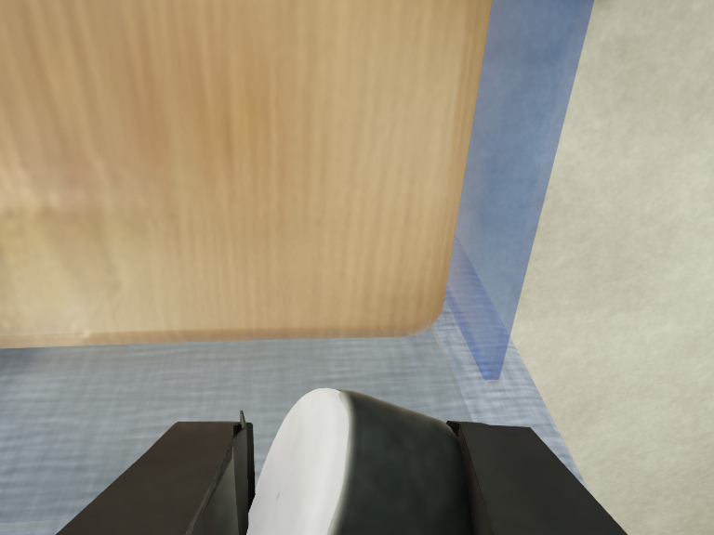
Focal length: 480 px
Q: Which object, the surface at (105, 236) or the surface at (299, 30), has more distance to the camera?
A: surface at (105, 236)
Q: the surface at (620, 426) further from lens than the surface at (69, 293)
A: Yes
Q: Which is further off, the surface at (292, 479) or the surface at (585, 416)?
A: surface at (585, 416)
Q: How distant is the surface at (585, 416) from the surface at (69, 293)? Give it in centimetres. Digits only.
A: 127.8
Q: Tell me the distance from the camera to the surface at (29, 151). Give it in centimetres. Digits only.
A: 12.4
